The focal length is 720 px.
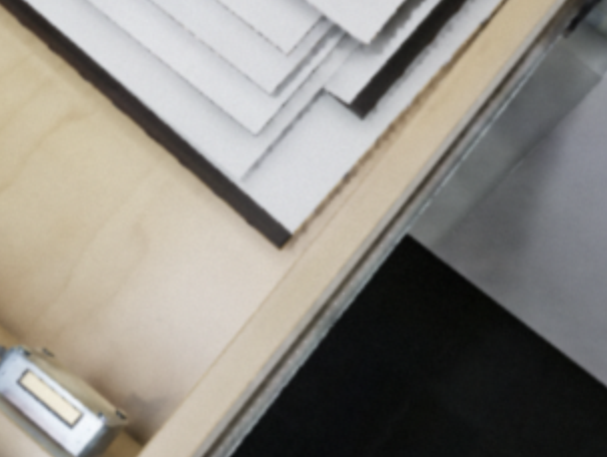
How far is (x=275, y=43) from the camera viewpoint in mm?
293

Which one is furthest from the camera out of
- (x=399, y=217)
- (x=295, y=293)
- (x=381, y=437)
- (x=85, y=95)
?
(x=381, y=437)

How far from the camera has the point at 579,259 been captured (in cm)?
59.0

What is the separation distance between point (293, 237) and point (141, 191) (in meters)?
0.07

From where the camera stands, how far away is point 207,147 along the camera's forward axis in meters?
0.30

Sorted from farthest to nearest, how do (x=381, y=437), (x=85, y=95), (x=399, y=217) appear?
(x=381, y=437) → (x=85, y=95) → (x=399, y=217)

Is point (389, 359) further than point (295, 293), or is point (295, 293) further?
point (389, 359)

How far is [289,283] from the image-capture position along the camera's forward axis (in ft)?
0.71

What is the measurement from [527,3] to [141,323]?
18.8 cm

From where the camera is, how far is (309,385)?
0.98 meters

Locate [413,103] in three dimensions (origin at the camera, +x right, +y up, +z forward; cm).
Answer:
(4.8, 5.4, 31.3)

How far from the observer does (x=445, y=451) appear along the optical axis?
3.150ft

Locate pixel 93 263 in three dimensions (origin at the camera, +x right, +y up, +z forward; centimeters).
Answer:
(-8.7, -1.5, 30.2)

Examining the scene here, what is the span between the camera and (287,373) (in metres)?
0.25

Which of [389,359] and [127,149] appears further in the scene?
[389,359]

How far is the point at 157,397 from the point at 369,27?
0.17m

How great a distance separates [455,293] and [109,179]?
761mm

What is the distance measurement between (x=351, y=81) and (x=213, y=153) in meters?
0.06

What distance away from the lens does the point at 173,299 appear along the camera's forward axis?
0.978 ft

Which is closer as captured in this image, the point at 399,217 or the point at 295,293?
the point at 295,293

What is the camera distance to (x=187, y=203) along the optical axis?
30.6 centimetres

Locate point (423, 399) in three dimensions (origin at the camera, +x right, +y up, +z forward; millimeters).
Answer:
(163, -232, 974)

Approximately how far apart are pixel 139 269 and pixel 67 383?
0.260ft
